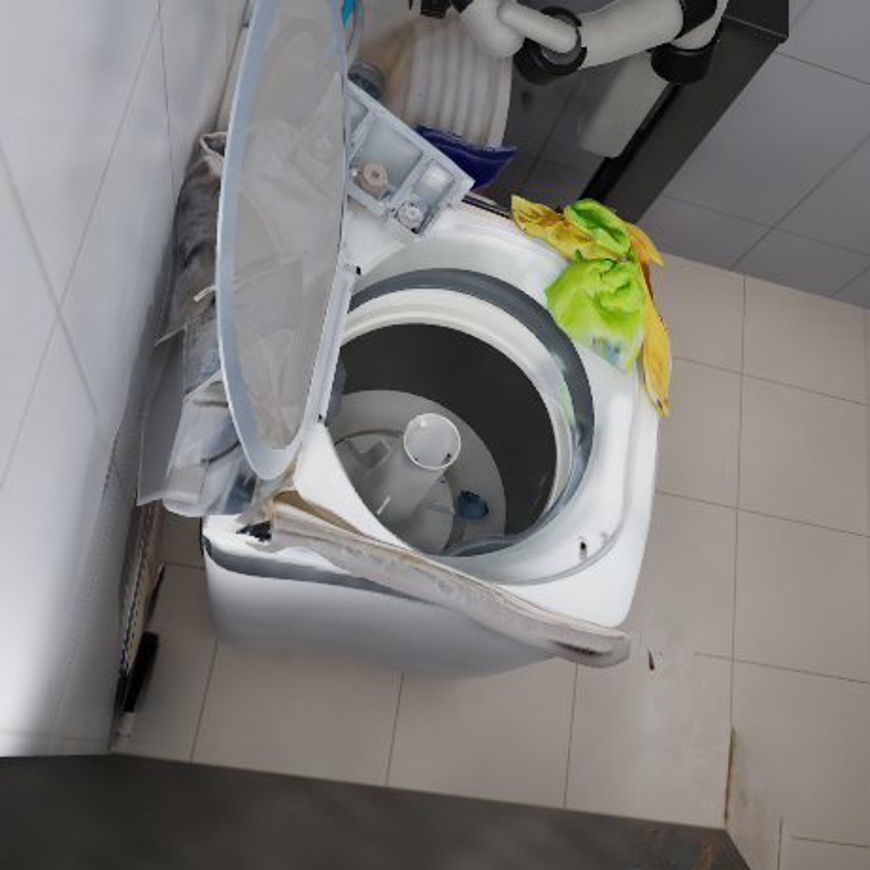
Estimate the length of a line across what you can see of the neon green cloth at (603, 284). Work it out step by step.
Actual size ≈ 14.4 cm
Edges: (559, 273), (645, 295)
Size in the image = sqrt((645 - 559)^2 + (295 - 273)^2) = 89 px
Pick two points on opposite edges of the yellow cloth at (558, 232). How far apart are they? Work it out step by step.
Actual size ≈ 17.3 cm
Edges: (511, 207), (605, 258)
Size in the image = sqrt((605 - 511)^2 + (258 - 207)^2) = 107 px
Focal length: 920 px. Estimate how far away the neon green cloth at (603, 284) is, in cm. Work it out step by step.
Depth = focal length * actual size / size in the image = 920 * 14.4 / 89 = 148.9 cm
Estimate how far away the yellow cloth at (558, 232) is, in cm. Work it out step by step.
Depth = focal length * actual size / size in the image = 920 * 17.3 / 107 = 148.7 cm
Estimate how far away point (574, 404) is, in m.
1.604
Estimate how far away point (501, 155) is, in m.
1.419
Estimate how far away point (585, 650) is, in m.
1.360
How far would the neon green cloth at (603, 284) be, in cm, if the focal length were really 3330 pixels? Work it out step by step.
Depth = focal length * actual size / size in the image = 3330 * 14.4 / 89 = 538.8 cm
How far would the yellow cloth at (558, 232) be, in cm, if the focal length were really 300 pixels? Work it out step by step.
Depth = focal length * actual size / size in the image = 300 * 17.3 / 107 = 48.5 cm
